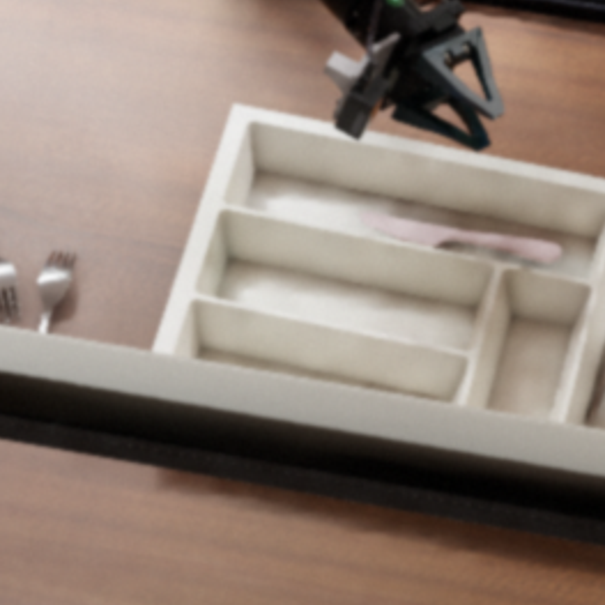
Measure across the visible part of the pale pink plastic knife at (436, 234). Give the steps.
Physical size ≈ 17.0 cm
Endpoints: (363, 222), (560, 255)
Apparent size = √((560 - 363)² + (255 - 222)²) = 200 px
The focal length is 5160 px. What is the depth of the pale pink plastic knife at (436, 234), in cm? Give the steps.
Depth = focal length · physical size / apparent size = 5160 · 17.0 / 200 = 438.6 cm
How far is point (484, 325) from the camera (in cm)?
428.6
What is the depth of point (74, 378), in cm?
383.0
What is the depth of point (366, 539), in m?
4.206
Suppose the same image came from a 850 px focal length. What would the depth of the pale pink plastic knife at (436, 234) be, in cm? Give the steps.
Depth = focal length · physical size / apparent size = 850 · 17.0 / 200 = 72.2 cm
